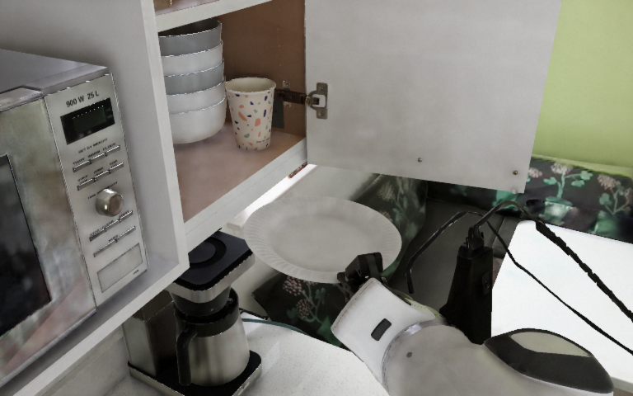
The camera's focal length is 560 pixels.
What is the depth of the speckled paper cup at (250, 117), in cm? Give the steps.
True size ≈ 13.3 cm
Edges: (250, 77), (250, 150)
Size in pixels = 150 - 77 = 73 px
Depth = focal length · true size / size in pixels = 560 · 13.3 / 73 = 102.0 cm
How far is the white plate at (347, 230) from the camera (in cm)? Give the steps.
True size ≈ 22.2 cm
Edges: (244, 239), (401, 239)
Size in pixels = 401 - 244 = 157 px
Depth = focal length · true size / size in pixels = 560 · 22.2 / 157 = 79.2 cm
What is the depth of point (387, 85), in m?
0.94
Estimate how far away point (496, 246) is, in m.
2.42
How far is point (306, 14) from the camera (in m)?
0.93
